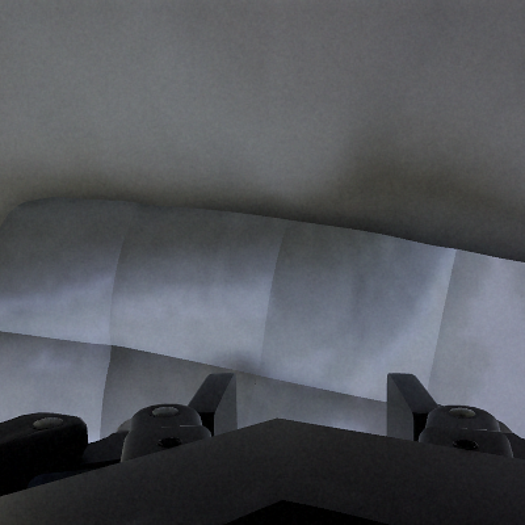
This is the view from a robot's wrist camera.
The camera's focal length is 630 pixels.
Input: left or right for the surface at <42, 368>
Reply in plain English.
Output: That's left.
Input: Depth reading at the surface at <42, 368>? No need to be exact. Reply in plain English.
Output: Close to 22 cm.
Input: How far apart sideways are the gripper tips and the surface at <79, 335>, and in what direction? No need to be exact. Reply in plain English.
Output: Maybe 8 cm left.
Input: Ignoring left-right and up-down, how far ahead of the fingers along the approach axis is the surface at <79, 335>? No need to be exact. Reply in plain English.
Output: It's 7 cm.
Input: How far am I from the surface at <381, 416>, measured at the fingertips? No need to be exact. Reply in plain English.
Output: 5 cm in a straight line.
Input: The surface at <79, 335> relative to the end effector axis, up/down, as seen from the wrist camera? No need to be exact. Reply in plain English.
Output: Nudge it 1 cm up.
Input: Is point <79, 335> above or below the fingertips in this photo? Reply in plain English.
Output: In the photo, point <79, 335> is above the fingertips.
